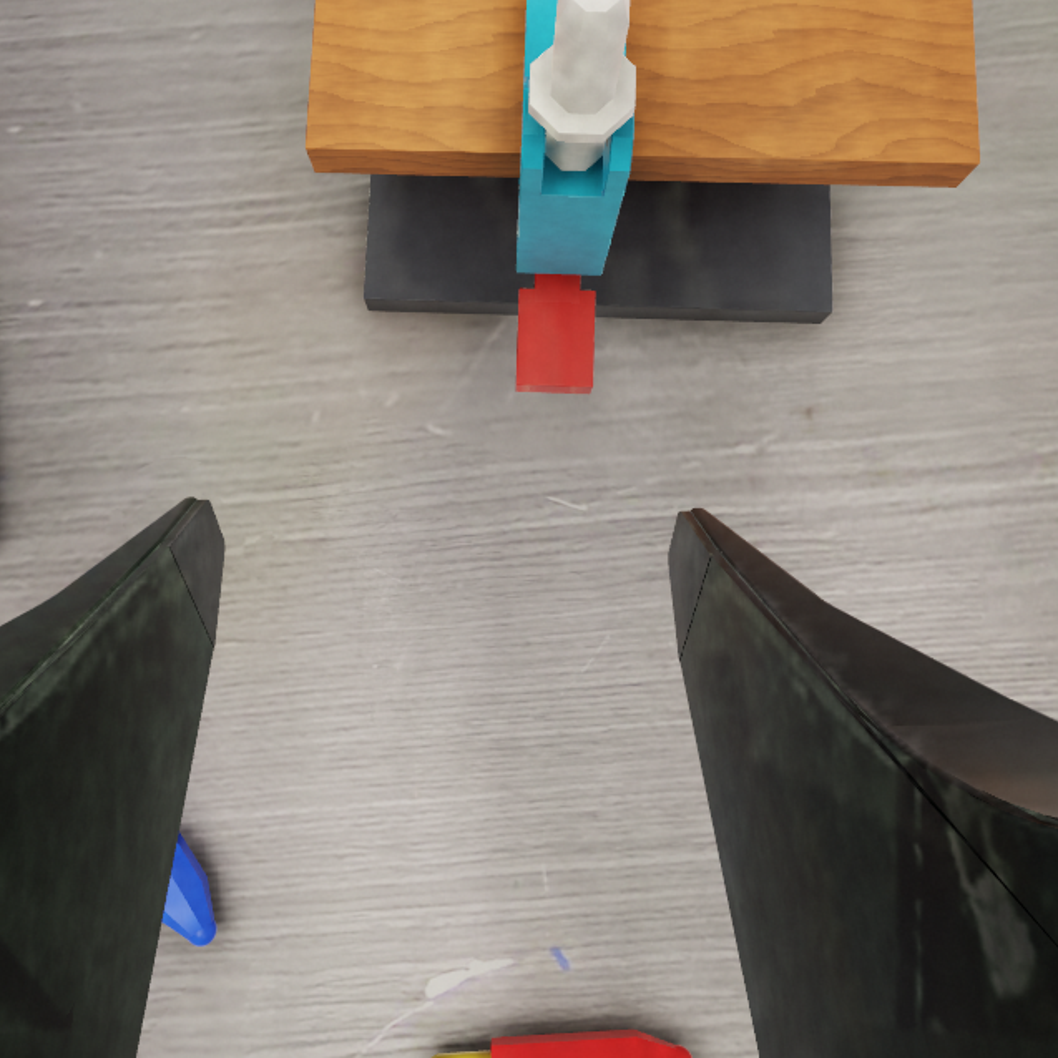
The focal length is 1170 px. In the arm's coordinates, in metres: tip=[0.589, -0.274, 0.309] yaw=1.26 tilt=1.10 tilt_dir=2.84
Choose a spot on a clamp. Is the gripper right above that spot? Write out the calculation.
Clamp: pixel (602, 82)
Going straight down, the gripper lands at: (473, 593)
Gap right in the picture: about 0.027 m
Gap up in the picture: about 0.081 m
Picture right, in the arm's axes = (cos(yaw), sin(yaw)) = (cos(1.26), sin(1.26)) = (0.306, 0.952)
Picture up, in the arm's axes = (-sin(yaw), cos(yaw)) = (-0.952, 0.306)
Move = gap right * picture right + gap up * picture up = 0.027 * (0.306, 0.952) + 0.081 * (-0.952, 0.306) = (-0.069, 0.050) m
New position = tip + move = (0.589, -0.274) + (-0.069, 0.050) = (0.520, -0.224) m
Distance to move = sqrt((-0.069)^2 + 0.050^2) = 0.085 m
Lined up (within 0.02 m)? 0.085 >= 0.02, so no
